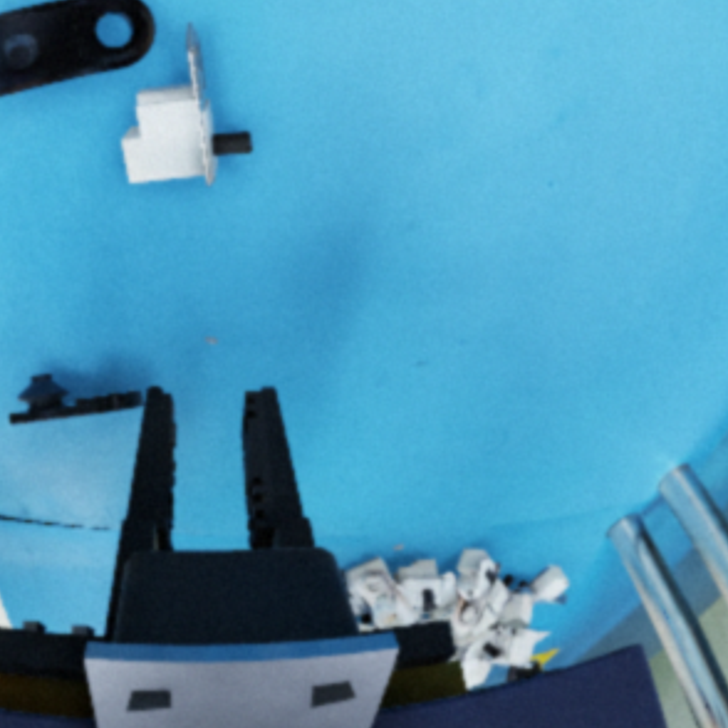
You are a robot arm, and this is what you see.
**Estimate depth: the black elongated component at (38, 390). Round it.**
6 inches

**Camera distance of the spot at (394, 716)? Round it.**
3 inches

**What's the depth of the white component at (157, 154) in this frame? Round it.**
5 inches

**Please tell me the depth of the spot at (261, 402) as seen from the camera. Round it.**
5 inches

**what's the real distance the spot at (256, 434) to the black elongated component at (38, 390)
Round it.**
4 inches

